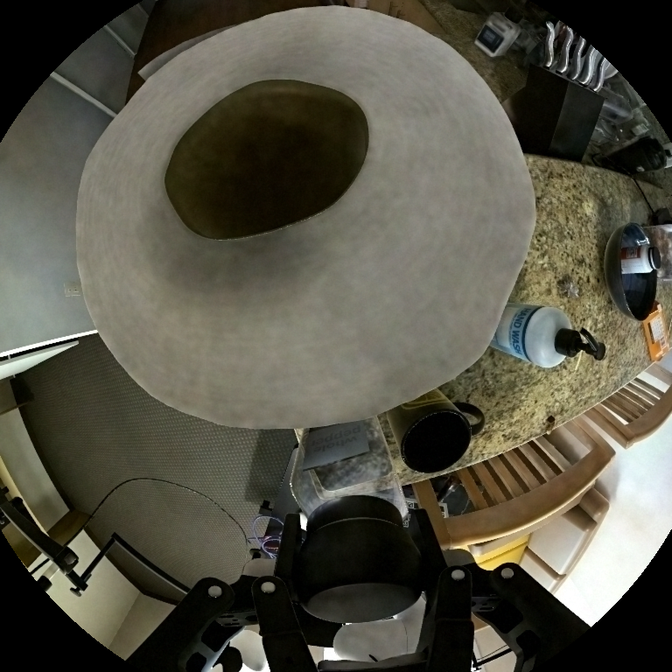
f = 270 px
(1) Gripper-frame vertical error to the pump bottle at (544, 327)? Give it in inches.
Solution: 3.3 in up
(2) What is the forward (approach-axis) distance from the jaw tips to the black mug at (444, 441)? Give it in inches.
Solution: 7.4 in
(3) What's the fingertip-to-target distance if the target is the white paper towel roll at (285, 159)? Give it in inches.
Solution: 6.6 in
(4) Camera view: the pump bottle at (544, 327) left or right of the gripper?
Solution: right
(5) Estimate how much forward motion is left before the fingertips draw level with the pump bottle at (544, 327). Give it in inches.
Solution: 4.6 in
(6) Do I correct left or right to get aligned with the black mug?
Solution: right
